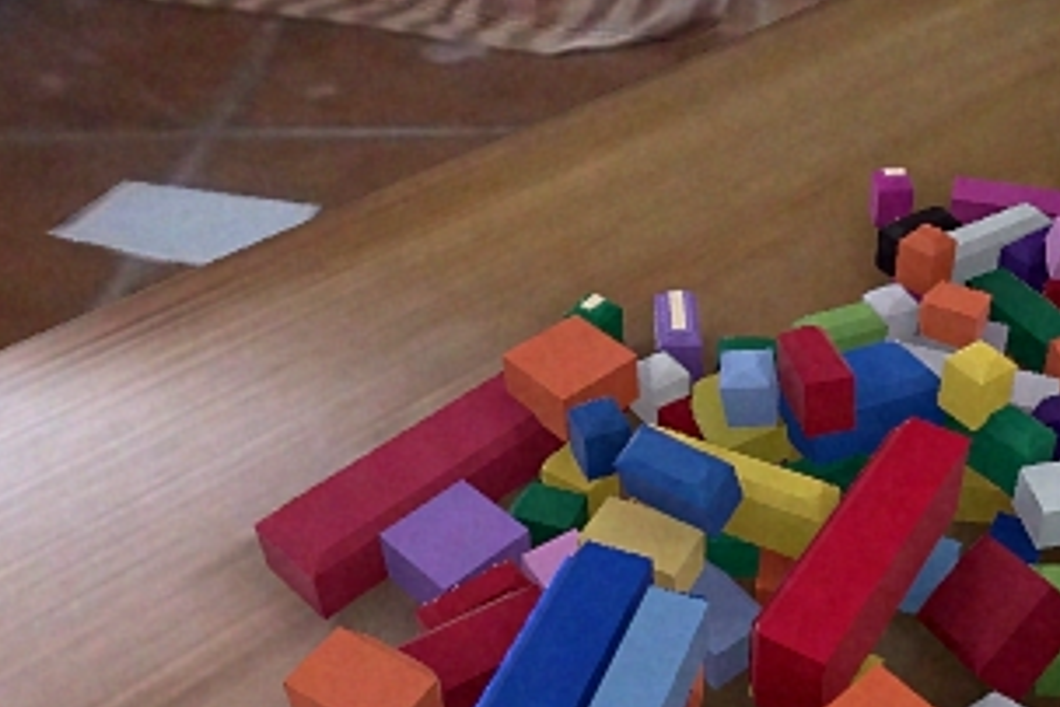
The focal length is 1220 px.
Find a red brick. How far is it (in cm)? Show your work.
Pixel: (355, 502)
Edges: (280, 579), (531, 411)
Size in the image = sqrt((531 - 280)^2 + (579 - 411)^2) = 302 px
Real size ≈ 4.7 cm
Distance = focal length * real size / size in the image = 1220 * 4.7 / 302 = 19.0 cm
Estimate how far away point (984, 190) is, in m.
0.27
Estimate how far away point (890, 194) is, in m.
0.27
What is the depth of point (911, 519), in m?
0.17
